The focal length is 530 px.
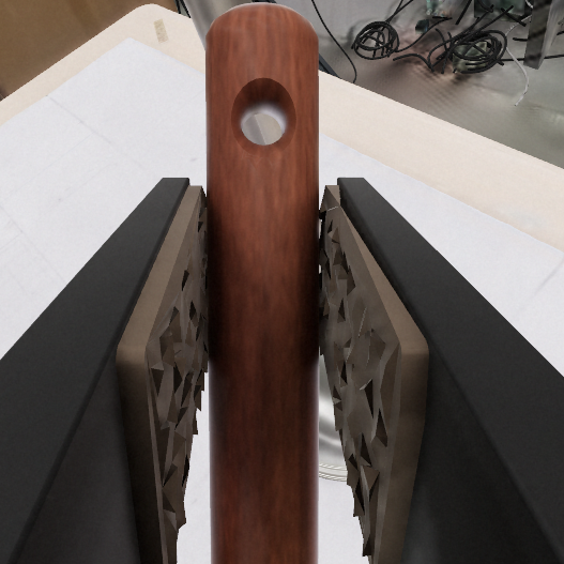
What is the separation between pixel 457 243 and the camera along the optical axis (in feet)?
1.250

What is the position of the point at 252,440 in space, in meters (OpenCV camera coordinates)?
(-0.004, 0.022, 0.074)

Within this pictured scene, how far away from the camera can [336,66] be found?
1606 mm

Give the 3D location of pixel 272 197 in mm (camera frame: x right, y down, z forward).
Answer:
(-1, -11, 70)

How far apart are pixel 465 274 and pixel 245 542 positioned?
12.66 inches

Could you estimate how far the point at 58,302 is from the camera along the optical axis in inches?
1.62

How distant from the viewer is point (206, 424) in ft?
1.166

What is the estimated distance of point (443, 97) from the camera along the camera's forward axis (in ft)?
4.628

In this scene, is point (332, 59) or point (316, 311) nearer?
point (316, 311)

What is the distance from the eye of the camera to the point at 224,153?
0.071 metres

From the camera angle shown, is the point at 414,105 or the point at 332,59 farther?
the point at 332,59

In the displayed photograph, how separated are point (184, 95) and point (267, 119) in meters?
0.436

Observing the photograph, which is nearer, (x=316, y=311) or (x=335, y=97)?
(x=316, y=311)

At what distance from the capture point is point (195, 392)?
65 millimetres

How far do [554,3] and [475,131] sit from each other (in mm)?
355

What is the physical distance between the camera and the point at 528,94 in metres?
1.337
